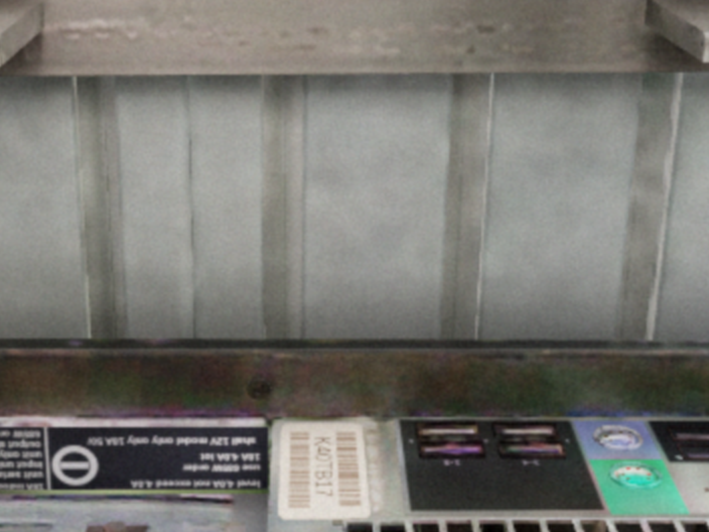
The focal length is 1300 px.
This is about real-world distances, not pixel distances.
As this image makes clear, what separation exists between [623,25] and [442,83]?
39 mm

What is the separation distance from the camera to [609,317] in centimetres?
29.5

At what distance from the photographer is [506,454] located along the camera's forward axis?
261 millimetres

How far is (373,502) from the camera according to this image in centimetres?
24.6

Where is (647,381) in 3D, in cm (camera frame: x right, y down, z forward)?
(6.2, 2.5, 27.7)

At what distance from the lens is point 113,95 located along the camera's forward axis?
0.286 meters

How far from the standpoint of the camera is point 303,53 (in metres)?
0.263

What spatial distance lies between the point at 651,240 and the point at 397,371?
7.1 cm

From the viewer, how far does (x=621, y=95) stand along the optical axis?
27.7 cm

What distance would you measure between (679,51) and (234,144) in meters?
0.094

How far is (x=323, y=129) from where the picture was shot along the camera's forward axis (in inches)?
10.93

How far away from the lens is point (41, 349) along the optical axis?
0.889ft

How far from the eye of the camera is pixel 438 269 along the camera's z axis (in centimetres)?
28.9

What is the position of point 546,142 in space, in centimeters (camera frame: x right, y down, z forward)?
(4.1, -2.6, 28.0)

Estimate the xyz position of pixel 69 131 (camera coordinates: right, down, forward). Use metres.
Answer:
(-0.061, -0.029, 0.276)
